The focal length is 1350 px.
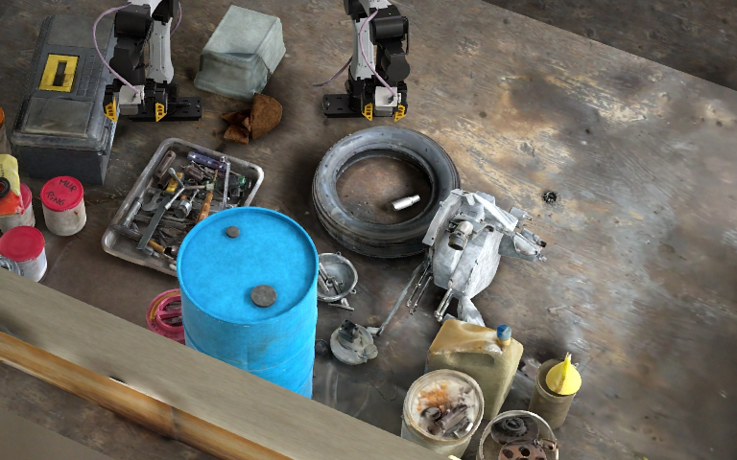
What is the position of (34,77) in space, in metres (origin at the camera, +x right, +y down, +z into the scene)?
(-0.859, -0.393, 3.476)

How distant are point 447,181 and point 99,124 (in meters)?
0.901

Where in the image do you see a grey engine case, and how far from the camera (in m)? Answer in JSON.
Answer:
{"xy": [468, 248], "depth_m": 3.254}

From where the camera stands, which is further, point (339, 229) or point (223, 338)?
point (339, 229)

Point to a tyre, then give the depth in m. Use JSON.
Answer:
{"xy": [444, 175], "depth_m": 3.528}

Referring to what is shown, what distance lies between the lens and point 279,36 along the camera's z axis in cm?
377.6

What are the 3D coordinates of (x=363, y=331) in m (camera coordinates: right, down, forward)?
(-0.013, 0.246, 3.284)

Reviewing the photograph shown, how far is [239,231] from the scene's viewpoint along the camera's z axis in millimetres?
2815

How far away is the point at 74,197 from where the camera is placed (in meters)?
3.383

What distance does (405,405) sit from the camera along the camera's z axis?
3001mm

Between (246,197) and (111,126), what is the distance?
15.36 inches

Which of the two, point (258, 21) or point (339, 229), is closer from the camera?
point (339, 229)

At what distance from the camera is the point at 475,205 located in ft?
10.752

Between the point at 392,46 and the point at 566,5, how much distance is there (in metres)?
1.005

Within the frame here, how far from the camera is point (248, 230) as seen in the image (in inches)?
111.27

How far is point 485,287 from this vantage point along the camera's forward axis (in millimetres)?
3394

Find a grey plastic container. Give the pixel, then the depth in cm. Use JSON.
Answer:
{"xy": [249, 36], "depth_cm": 369.2}

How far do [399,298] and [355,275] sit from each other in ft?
0.424

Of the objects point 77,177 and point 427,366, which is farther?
point 77,177

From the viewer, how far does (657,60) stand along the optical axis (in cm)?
391.2
